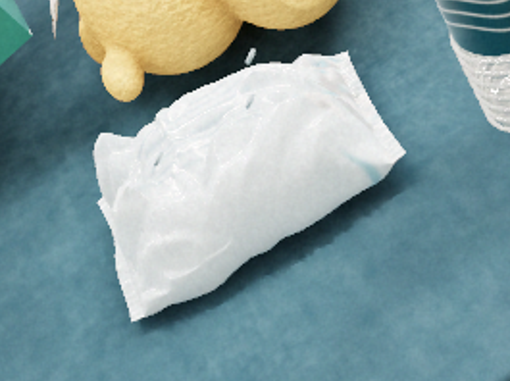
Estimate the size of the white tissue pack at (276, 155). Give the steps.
Real span: about 16.7 cm
Edges: (113, 232), (375, 110)
Apparent span = sqrt((375 - 113)^2 + (232 - 110)^2) = 289 px
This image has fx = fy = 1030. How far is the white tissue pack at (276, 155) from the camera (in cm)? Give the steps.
Depth = focal length * real span / apparent span = 1030 * 16.7 / 289 = 59.5 cm
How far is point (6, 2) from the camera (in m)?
0.698
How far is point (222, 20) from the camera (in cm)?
65.0
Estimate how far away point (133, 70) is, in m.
0.649
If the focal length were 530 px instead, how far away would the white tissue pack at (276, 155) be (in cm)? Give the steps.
Depth = focal length * real span / apparent span = 530 * 16.7 / 289 = 30.6 cm
